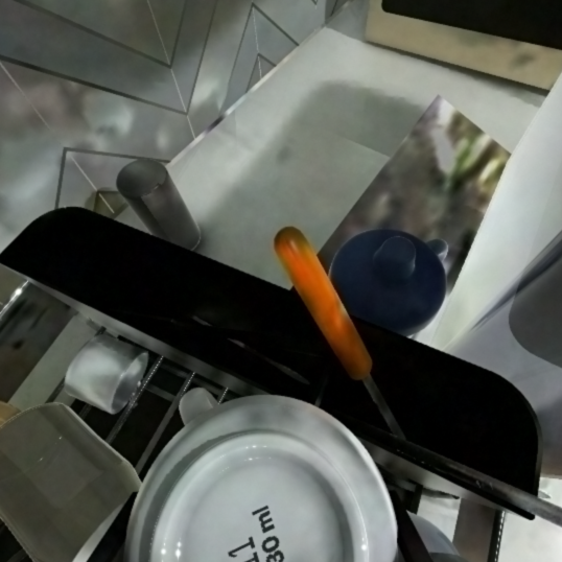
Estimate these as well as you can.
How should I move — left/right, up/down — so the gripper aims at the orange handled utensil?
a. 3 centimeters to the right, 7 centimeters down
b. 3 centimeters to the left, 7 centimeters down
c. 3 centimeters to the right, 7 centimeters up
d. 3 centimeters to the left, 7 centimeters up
c
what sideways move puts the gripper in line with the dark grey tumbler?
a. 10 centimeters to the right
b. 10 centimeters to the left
b
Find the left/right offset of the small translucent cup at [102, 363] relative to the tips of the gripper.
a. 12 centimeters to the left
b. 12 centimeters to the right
a
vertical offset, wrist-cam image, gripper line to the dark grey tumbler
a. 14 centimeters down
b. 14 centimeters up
b
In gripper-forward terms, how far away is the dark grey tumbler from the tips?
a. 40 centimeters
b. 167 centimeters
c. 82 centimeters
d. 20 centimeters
d
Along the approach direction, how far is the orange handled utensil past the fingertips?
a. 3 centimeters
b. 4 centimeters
a
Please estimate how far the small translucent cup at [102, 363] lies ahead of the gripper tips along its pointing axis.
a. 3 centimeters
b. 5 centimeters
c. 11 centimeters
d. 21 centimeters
c
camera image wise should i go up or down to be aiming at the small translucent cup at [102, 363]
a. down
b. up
b
